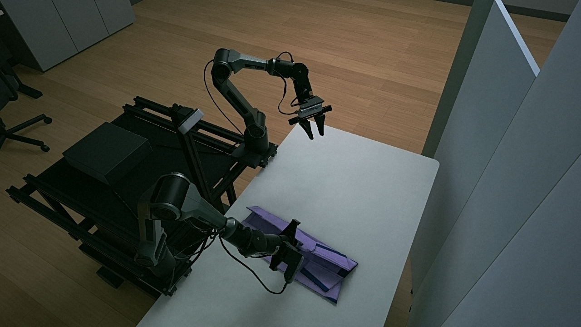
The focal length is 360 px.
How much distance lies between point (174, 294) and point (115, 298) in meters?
1.004

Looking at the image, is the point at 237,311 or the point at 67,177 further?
the point at 67,177

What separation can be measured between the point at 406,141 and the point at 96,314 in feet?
7.285

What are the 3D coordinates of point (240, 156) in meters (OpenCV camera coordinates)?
(-0.200, -0.028, 1.434)

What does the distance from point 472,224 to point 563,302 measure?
0.782m

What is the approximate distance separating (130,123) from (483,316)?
1.605 m

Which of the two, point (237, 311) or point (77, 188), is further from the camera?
point (77, 188)

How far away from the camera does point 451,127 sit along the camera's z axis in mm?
1472

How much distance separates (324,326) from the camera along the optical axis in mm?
1031

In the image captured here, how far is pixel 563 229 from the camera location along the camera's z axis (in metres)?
0.417

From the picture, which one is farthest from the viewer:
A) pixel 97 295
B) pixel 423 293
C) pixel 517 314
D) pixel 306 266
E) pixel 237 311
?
pixel 97 295

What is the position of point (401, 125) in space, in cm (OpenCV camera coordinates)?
(85.9, -29.7, 275.6)

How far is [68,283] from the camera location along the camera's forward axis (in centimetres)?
195.6

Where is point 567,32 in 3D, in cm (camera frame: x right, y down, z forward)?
(56.9, -26.8, 73.1)

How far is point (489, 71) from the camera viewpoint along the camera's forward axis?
1.142 metres

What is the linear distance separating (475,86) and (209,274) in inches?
43.96

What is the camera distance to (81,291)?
6.303 ft

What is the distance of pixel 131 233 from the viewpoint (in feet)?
4.051

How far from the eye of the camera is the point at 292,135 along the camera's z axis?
5.257 feet

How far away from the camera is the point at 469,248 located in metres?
0.991

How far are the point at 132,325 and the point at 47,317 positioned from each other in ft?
1.505

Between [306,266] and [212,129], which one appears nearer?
[306,266]

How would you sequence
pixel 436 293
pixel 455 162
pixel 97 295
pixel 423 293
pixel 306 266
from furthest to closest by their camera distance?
pixel 97 295
pixel 423 293
pixel 455 162
pixel 436 293
pixel 306 266
